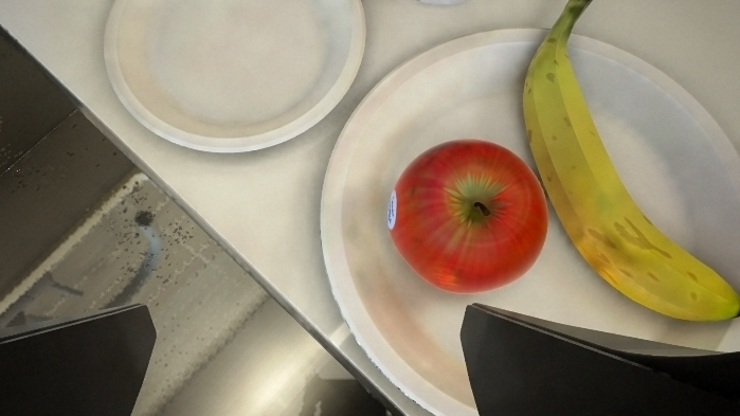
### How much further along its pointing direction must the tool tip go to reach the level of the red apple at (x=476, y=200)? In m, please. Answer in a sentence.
The approach-axis offset between the TCP and the red apple at (x=476, y=200) is 0.107 metres.

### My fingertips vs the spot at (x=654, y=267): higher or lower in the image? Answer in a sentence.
The fingertips are lower in the image.

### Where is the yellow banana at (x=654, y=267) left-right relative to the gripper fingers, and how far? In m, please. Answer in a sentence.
To line the gripper up with the yellow banana at (x=654, y=267), it needs to move 0.159 metres to the right.

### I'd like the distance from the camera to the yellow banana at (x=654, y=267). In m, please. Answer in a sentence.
The range from the camera to the yellow banana at (x=654, y=267) is 0.260 metres.

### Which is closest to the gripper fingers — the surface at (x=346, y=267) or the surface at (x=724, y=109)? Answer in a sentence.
Comparing distances from the fingertips to the surface at (x=346, y=267) and to the surface at (x=724, y=109), the shorter one belongs to the surface at (x=346, y=267).

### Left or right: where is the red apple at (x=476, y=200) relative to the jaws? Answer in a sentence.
Relative to my fingers, the red apple at (x=476, y=200) is on my right.

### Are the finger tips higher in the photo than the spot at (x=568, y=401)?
Yes.

